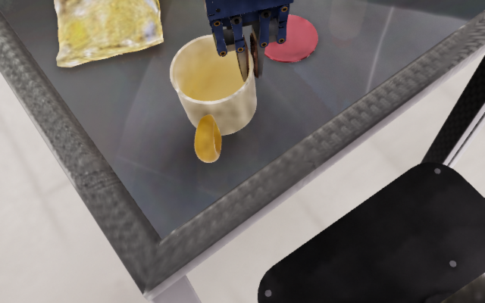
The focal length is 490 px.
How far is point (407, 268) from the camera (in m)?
0.905
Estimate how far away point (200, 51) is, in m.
0.570
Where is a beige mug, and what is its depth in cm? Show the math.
Location: (197, 61)
Edges: (200, 37), (233, 132)
Size in the image = √((233 - 200)² + (132 - 37)²) = 101 px
Physical size ≈ 11.5 cm
Distance from the camera = focal length × physical size / size in the image = 490 × 11.5 / 101 = 55.8 cm
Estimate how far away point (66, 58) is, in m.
0.704
